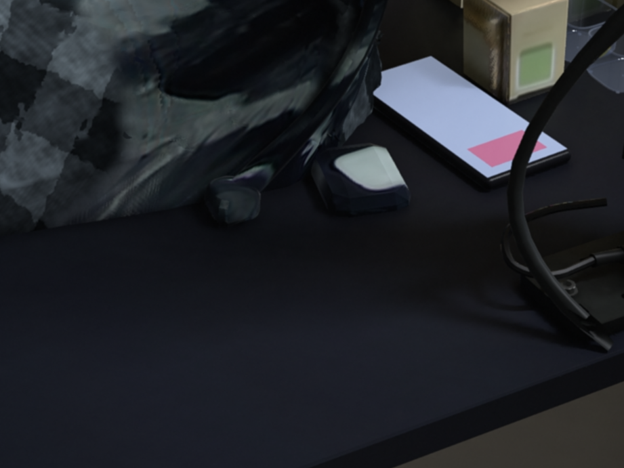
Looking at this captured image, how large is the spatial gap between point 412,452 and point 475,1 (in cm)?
39.1

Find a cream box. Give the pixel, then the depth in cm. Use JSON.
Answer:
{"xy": [498, 58], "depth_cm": 124.9}

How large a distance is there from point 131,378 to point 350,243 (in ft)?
0.594

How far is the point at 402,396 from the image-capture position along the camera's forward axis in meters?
0.994

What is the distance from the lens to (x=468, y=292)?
42.33 inches

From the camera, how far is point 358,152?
3.847ft

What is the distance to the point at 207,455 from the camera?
3.119ft

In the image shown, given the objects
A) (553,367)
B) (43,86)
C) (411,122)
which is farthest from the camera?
(411,122)

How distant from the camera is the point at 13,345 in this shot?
102.4 cm

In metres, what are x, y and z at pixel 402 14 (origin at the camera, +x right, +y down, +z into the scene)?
(0.067, -0.163, 1.366)

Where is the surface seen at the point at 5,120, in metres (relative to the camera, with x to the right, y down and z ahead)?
(-0.183, -0.068, 1.096)

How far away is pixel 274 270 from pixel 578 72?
0.219 metres

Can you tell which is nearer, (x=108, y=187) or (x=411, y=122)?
(x=108, y=187)

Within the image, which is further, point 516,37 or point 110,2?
point 516,37

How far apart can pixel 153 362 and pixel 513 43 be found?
0.372m

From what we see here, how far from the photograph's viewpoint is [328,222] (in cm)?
113.3

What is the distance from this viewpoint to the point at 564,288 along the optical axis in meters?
1.052

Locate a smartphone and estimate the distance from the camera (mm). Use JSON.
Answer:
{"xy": [465, 116], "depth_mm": 1226}

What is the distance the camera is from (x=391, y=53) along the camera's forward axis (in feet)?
4.317
